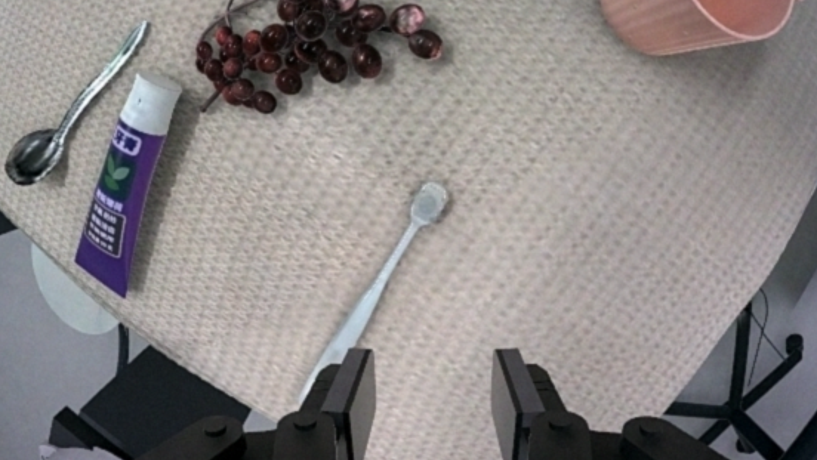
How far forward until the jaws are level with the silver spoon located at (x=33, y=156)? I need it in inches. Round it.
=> 5in.
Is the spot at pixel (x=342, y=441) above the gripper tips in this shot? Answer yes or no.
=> No.
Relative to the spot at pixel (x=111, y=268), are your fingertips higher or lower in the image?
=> Lower.
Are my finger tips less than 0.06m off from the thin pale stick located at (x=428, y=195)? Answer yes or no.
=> No.
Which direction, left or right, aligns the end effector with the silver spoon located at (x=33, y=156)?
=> Left.
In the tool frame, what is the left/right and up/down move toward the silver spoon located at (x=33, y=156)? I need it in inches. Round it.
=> Left: 12in; up: 3in.
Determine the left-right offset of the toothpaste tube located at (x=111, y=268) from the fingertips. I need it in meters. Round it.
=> Left: 0.22m.
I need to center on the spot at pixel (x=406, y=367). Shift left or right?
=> Left.
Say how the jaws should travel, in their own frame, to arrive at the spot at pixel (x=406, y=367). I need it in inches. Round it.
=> Left: 1in; down: 3in; forward: 7in.
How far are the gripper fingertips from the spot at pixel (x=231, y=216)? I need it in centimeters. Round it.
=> 20cm.
